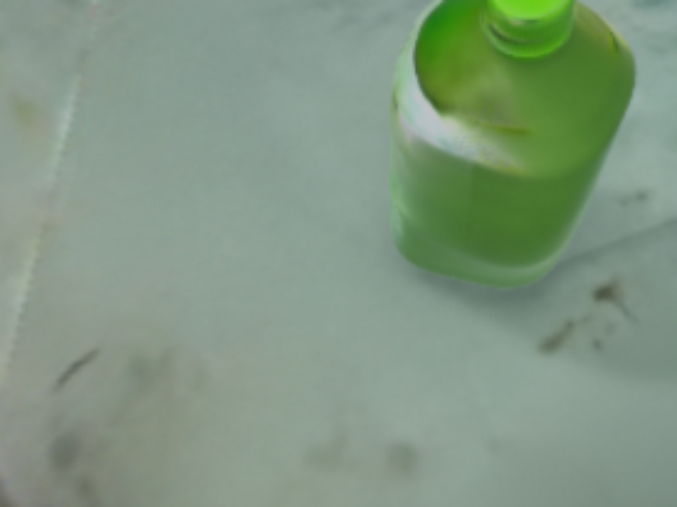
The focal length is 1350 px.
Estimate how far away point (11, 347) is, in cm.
64.9
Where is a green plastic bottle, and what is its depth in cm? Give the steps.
Location: (465, 154)
Edge pixels: (390, 110), (604, 161)
Span in the image = sqrt((604 - 390)^2 + (161 - 110)^2) = 220 px
True span ≈ 8.2 cm
Distance from the camera = focal length * true span / span in the image = 1350 * 8.2 / 220 = 50.3 cm
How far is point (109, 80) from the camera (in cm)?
70.8
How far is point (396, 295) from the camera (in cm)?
63.9
